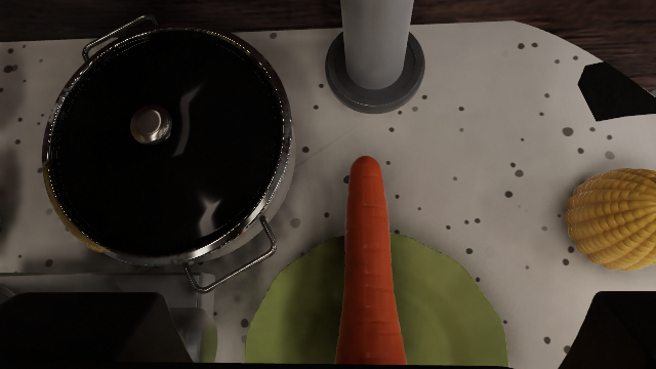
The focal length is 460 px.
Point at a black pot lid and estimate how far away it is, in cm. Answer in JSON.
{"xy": [134, 175], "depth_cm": 17.1}
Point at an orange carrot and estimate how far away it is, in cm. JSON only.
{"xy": [382, 340], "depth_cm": 15.4}
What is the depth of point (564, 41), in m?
0.21
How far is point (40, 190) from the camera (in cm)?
21.3
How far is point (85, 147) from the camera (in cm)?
17.7
